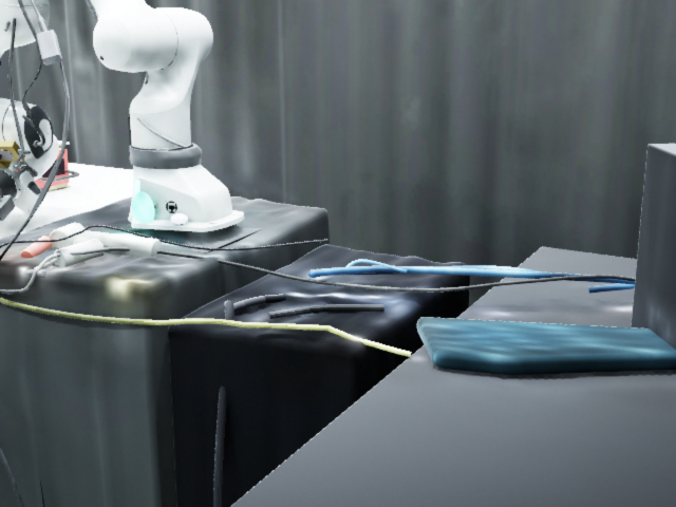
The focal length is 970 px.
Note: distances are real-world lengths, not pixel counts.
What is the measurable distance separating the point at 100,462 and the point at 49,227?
0.493 m

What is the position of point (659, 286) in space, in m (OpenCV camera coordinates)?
(0.487, 0.050, 1.471)

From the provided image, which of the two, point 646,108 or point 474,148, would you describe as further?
point 474,148

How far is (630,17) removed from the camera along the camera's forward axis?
214.3 centimetres

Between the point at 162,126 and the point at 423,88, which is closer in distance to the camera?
the point at 162,126

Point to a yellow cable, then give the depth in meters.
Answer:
(169, 323), 1.501 meters

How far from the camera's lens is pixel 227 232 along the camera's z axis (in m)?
1.841

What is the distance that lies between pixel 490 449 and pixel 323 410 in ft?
1.179

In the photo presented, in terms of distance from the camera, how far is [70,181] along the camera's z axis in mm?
2516

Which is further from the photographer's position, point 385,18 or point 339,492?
point 385,18

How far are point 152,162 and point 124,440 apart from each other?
1.674 ft

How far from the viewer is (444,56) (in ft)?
7.825

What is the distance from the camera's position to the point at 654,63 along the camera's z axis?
2.144m

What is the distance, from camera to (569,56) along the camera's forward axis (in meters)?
2.248

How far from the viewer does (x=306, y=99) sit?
2582 mm

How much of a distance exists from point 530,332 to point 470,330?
0.092 meters

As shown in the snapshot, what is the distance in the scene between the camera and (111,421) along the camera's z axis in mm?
1596

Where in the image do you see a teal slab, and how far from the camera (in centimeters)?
(473, 339), 146.5 centimeters

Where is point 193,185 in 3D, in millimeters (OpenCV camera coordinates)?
(-264, -125, 1782)
